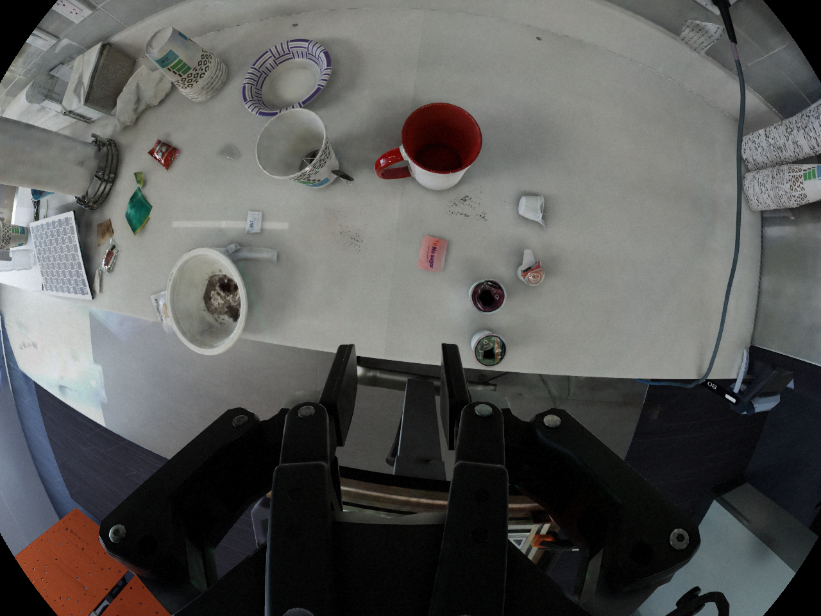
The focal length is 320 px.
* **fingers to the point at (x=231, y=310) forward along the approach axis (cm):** 30.3
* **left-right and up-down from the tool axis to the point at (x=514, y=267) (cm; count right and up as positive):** 15.1, -5.2
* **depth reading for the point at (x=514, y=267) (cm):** 43.6
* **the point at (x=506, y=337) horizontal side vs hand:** right
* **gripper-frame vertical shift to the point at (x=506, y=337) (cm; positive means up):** -14.7
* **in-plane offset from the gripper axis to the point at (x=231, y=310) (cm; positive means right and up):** -27.5, -11.3
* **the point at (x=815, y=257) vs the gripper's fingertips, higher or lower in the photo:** higher
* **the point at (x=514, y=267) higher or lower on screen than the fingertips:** higher
